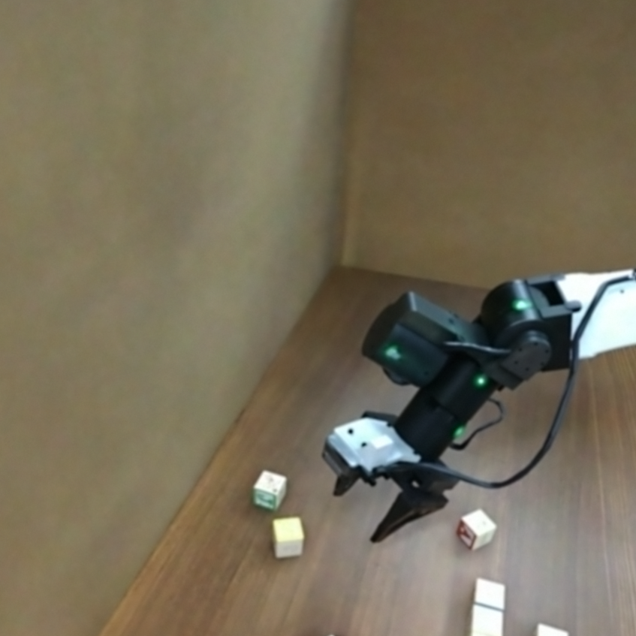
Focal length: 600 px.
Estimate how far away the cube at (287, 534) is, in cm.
68.1
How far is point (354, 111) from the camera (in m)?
1.077
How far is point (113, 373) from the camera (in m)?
0.503
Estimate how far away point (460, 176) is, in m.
1.114
